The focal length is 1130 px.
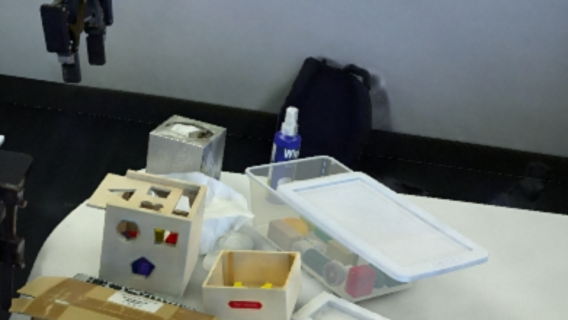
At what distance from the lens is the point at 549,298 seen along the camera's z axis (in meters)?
2.012

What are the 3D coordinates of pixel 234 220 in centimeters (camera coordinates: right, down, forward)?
(-8.6, 10.5, 196.2)

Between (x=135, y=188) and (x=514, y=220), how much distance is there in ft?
2.719

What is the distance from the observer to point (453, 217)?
2259mm

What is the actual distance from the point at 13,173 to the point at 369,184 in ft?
2.083

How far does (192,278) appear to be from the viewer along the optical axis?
6.165 ft

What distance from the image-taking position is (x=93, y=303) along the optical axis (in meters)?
1.640

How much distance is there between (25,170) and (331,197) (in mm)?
529

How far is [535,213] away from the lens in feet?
7.674

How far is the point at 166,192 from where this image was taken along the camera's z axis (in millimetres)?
1889

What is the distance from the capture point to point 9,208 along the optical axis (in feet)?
5.494

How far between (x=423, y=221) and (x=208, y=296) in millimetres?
416

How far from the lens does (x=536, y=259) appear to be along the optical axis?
2.145m

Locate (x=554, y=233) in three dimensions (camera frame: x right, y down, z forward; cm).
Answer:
(52.7, 14.4, 226.3)

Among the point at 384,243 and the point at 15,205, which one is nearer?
the point at 15,205
